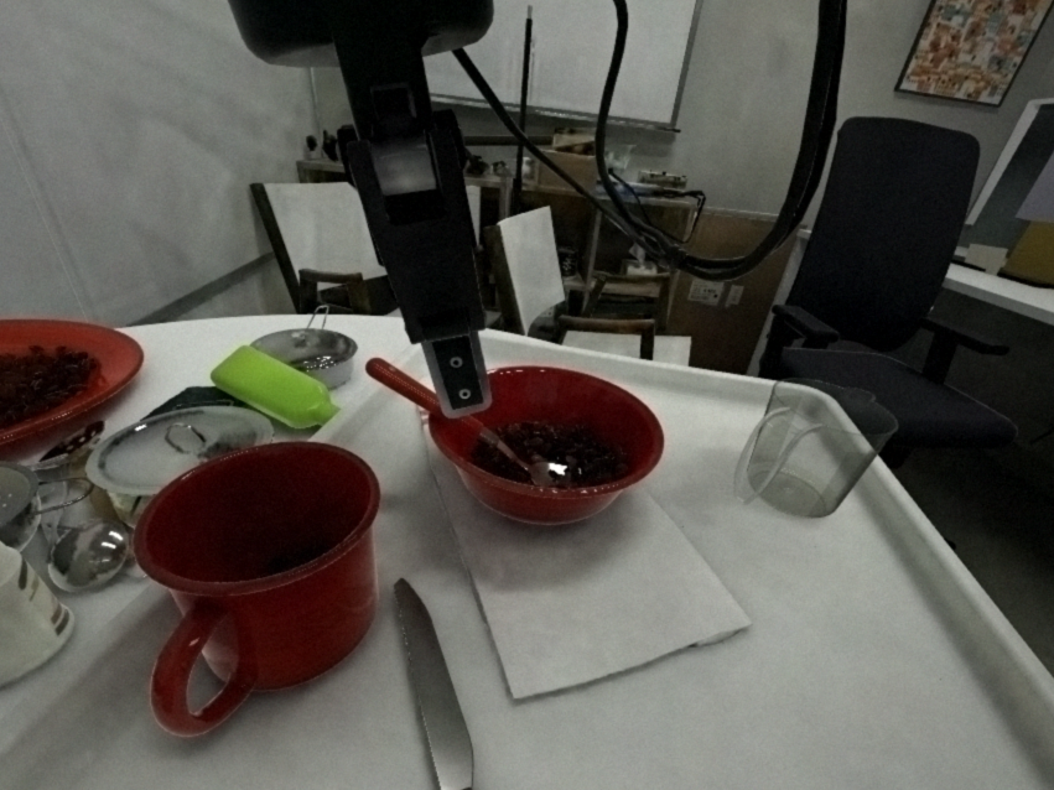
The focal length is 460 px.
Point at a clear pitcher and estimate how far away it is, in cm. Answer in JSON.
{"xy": [808, 446], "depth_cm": 31.4}
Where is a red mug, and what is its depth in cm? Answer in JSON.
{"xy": [212, 510], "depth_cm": 22.0}
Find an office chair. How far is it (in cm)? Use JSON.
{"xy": [918, 192], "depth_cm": 128.0}
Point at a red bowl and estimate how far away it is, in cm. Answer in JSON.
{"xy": [602, 412], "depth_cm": 37.8}
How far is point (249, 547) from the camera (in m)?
0.245
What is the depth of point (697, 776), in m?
0.197
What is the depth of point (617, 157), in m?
1.738
